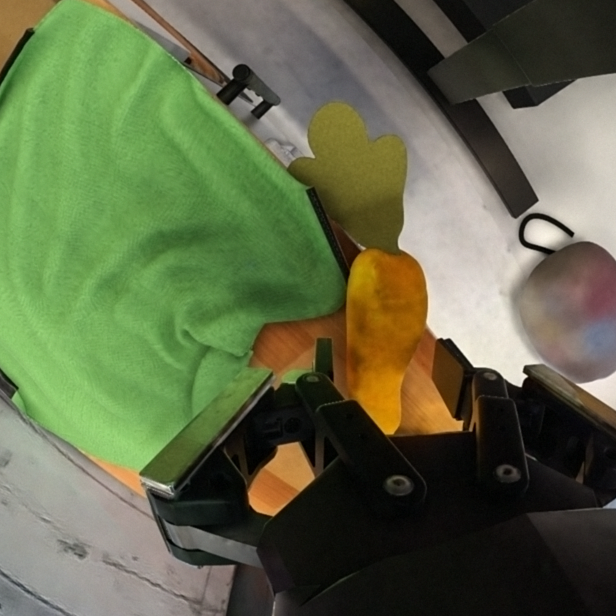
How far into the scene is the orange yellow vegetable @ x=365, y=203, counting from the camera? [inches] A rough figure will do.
It's roughly 6 inches from the lens.
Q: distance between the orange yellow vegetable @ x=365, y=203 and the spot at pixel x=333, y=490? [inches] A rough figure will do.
Roughly 5 inches in a straight line.
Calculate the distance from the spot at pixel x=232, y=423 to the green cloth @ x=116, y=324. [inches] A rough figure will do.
Around 5 inches, point to point.
